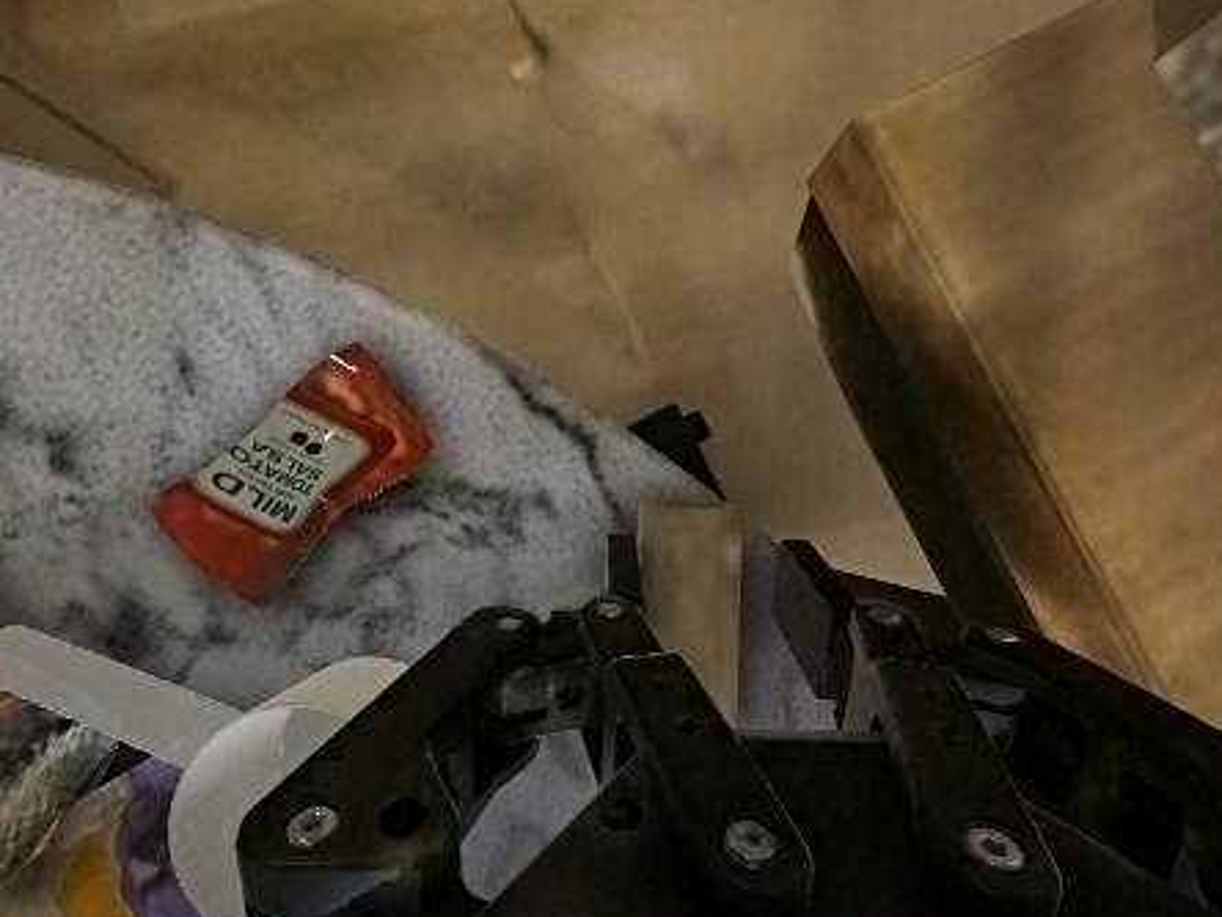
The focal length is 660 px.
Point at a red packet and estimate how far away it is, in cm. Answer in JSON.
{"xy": [295, 491], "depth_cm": 16.8}
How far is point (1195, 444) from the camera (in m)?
0.131
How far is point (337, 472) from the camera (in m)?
0.170
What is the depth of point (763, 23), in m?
0.970
